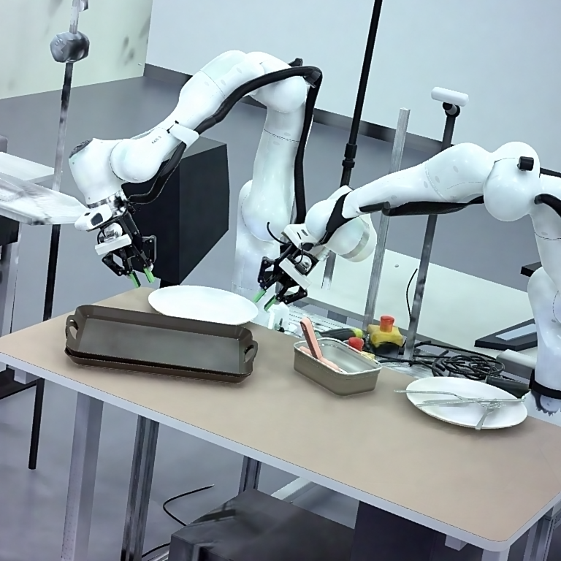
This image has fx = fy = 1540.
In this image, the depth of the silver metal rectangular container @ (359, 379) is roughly 3.24m.
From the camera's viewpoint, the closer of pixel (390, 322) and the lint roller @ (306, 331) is the lint roller @ (306, 331).
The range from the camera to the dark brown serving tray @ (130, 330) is 3.39m.
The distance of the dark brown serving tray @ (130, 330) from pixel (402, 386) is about 0.61m.
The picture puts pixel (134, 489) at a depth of 3.84m.
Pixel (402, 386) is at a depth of 3.35m.
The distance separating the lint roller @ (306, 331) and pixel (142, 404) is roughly 0.39m.
